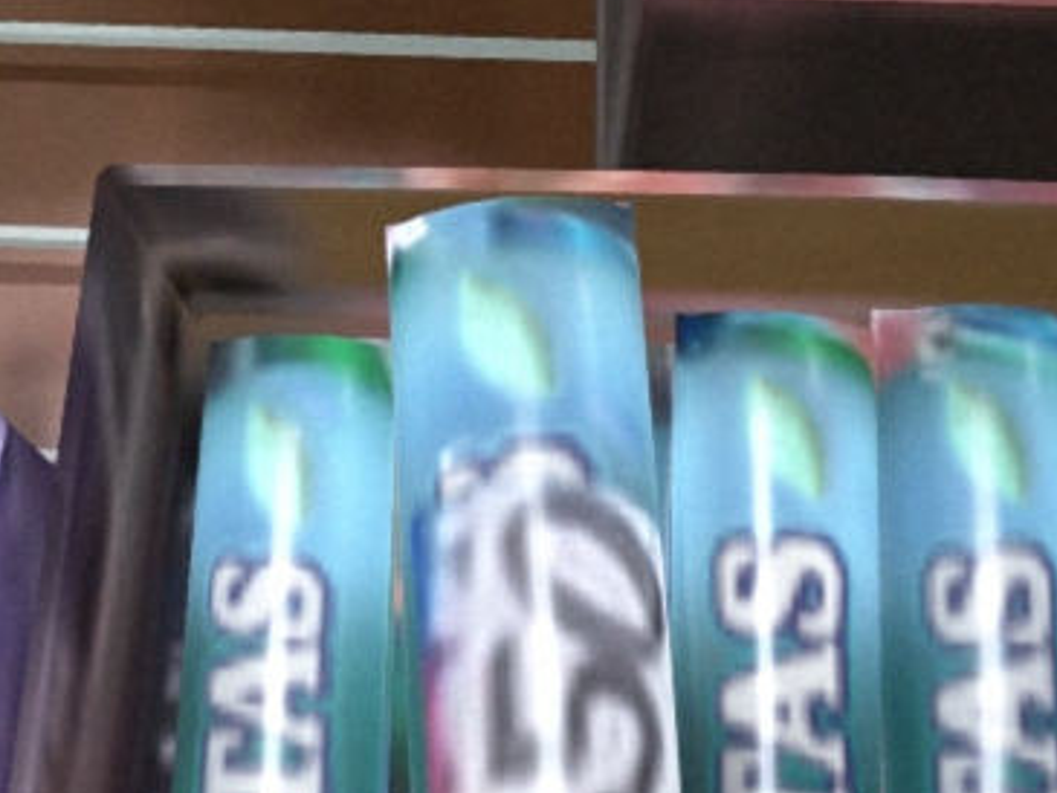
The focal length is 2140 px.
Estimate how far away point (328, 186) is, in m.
0.178
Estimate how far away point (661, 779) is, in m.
0.152
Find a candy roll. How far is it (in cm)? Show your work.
Position in the image: (537, 473)
Opposite edges: (408, 720), (674, 708)
Size in pixels = sqrt((674 - 408)**2 + (720 - 708)**2) = 266 px
Real size ~ 2.0 cm
Depth = focal length * real size / size in pixels = 2140 * 2.0 / 266 = 16.1 cm
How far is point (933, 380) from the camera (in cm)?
17.7
